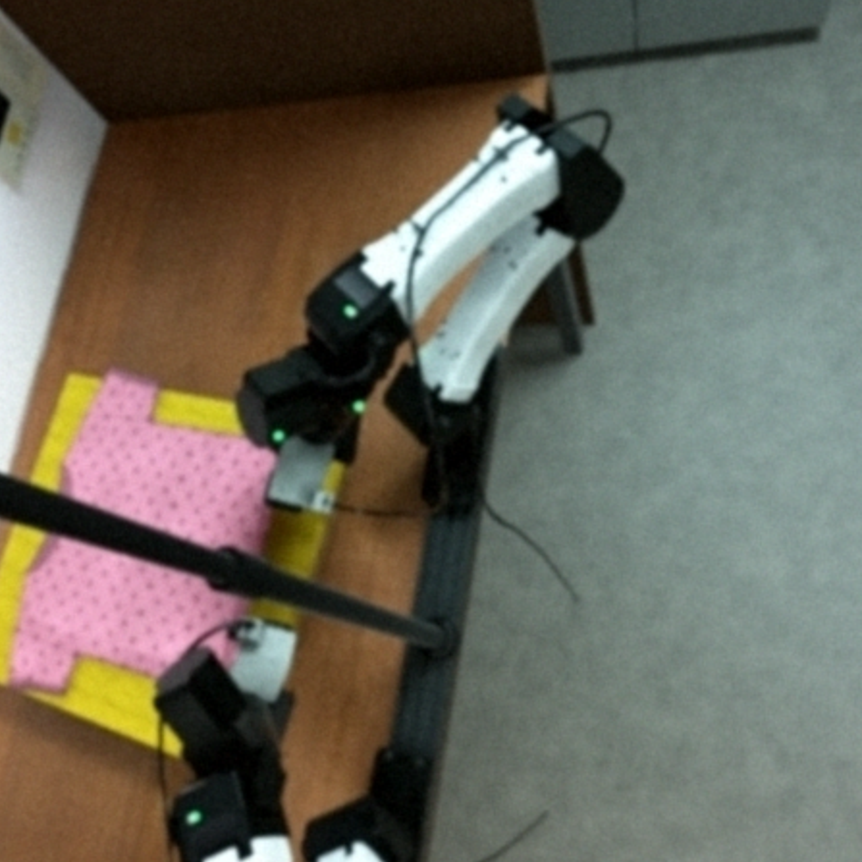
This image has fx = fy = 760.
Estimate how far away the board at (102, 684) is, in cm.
95.7
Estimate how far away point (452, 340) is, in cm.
78.6
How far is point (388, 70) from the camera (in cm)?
111.6
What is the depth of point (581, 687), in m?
1.575
